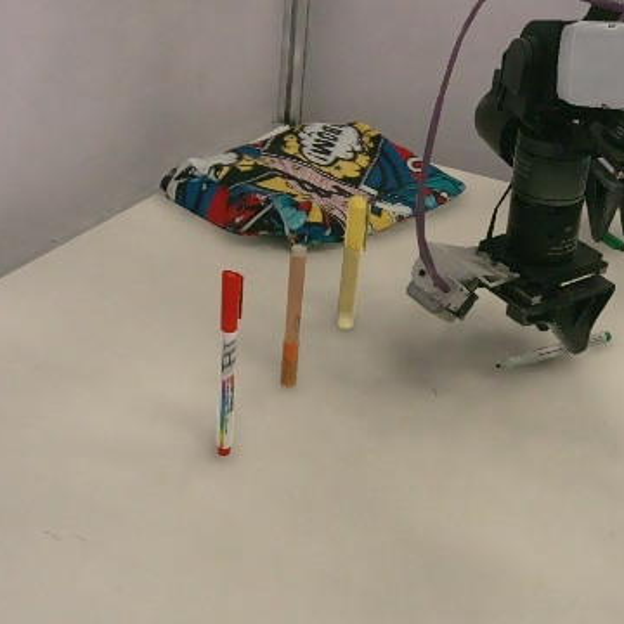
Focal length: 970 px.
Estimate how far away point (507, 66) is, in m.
0.696
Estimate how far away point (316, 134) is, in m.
1.137
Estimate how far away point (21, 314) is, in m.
0.800
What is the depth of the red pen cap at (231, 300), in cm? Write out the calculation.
Actual size ≈ 4.1 cm
Edge pixels: (230, 332), (233, 270)
Apparent size = √((233 - 230)² + (332 - 270)²) = 62 px
Distance = focal length · actual size / apparent size = 970 · 4.1 / 62 = 64.1 cm
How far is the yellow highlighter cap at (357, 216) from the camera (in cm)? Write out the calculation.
Actual size ≈ 4.3 cm
Edge pixels: (354, 249), (360, 198)
Apparent size = √((360 - 354)² + (249 - 198)²) = 51 px
Distance = focal length · actual size / apparent size = 970 · 4.3 / 51 = 81.8 cm
